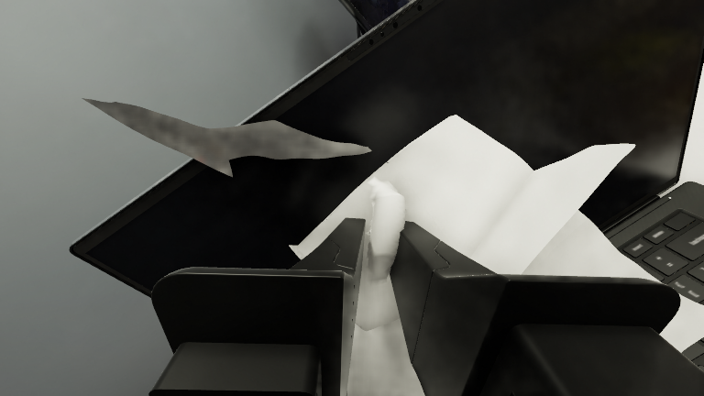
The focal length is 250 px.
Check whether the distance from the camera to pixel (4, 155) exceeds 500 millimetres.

yes

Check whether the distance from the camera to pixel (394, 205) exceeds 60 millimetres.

yes

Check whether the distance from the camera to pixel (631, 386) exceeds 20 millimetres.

yes

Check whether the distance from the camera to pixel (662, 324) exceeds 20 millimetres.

yes

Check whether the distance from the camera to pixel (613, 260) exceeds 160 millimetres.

no

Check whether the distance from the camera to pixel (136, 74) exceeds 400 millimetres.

yes

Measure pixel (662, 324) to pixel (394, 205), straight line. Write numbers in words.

fifty-seven millimetres

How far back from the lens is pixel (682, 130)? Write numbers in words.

one hundred eighty-two millimetres

